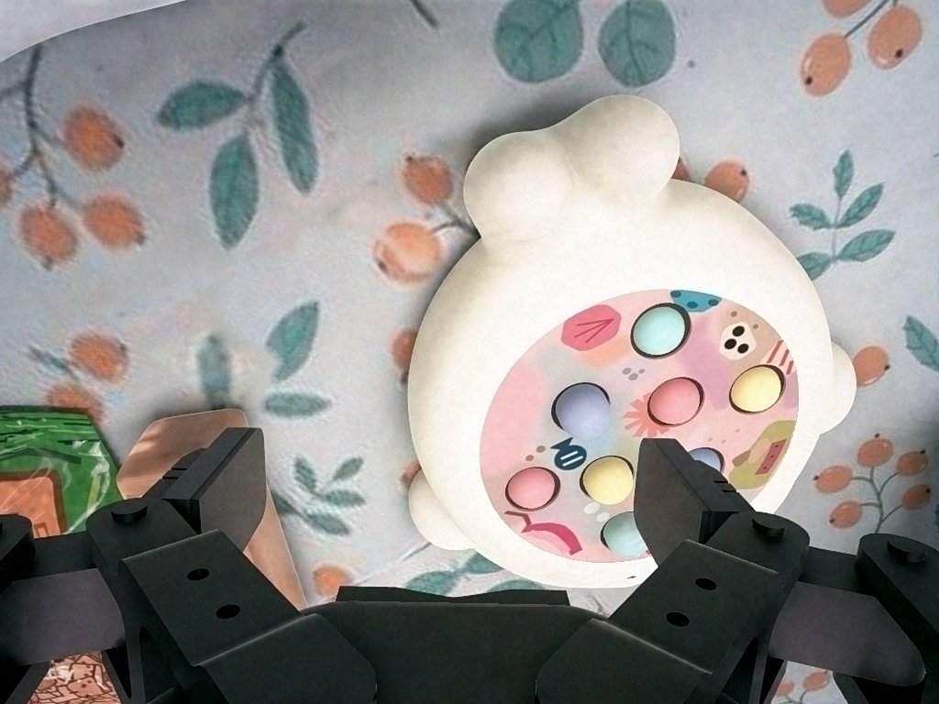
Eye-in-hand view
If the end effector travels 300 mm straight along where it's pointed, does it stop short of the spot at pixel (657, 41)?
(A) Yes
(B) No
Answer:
B
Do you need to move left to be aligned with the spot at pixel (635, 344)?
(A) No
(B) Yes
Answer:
A
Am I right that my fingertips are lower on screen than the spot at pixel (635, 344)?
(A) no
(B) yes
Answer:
B
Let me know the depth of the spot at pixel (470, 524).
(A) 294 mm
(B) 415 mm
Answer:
A
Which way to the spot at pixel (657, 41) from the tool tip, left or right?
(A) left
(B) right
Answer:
B
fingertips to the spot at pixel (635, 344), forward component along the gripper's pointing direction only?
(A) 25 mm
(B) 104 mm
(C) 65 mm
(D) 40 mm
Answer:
B
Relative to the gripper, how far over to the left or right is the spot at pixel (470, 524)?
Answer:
right: 7 mm
